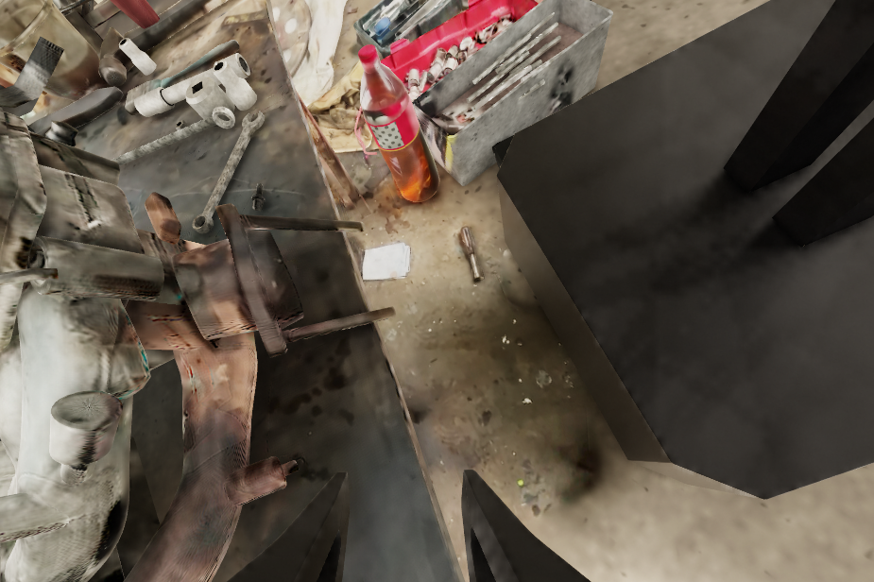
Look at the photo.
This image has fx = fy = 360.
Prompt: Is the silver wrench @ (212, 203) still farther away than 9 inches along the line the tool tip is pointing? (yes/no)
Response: Yes.

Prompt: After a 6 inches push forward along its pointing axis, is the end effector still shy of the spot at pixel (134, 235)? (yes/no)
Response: No.

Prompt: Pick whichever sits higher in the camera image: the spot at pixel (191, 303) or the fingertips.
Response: The spot at pixel (191, 303).

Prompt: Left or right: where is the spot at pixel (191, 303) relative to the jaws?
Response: Left.

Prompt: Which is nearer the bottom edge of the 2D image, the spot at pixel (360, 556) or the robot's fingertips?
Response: The spot at pixel (360, 556).

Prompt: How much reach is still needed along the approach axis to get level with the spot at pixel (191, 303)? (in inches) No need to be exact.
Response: 4 inches.

